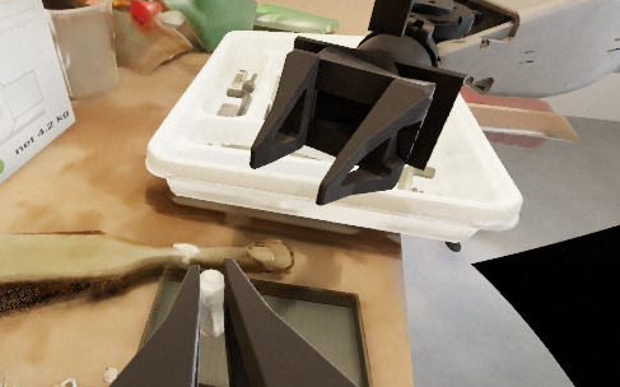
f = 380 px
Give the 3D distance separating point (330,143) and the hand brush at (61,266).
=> The segment joining point (330,143) and the hand brush at (61,266) has a length of 21.6 centimeters.
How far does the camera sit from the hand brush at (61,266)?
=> From where the picture was taken, the hand brush at (61,266) is about 24.5 centimeters away.
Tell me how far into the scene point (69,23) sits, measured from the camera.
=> Seen from the camera, point (69,23) lies at a depth of 40.1 centimeters.
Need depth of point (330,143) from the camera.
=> Point (330,143) is at a depth of 26.7 centimeters.
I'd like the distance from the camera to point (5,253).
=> In this image, the depth of point (5,253) is roughly 23.6 centimeters.
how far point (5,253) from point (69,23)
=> Straight-line distance, point (5,253) to point (69,23): 32.9 centimeters.
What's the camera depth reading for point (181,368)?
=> The distance between the lens and point (181,368) is 7.0 centimeters.
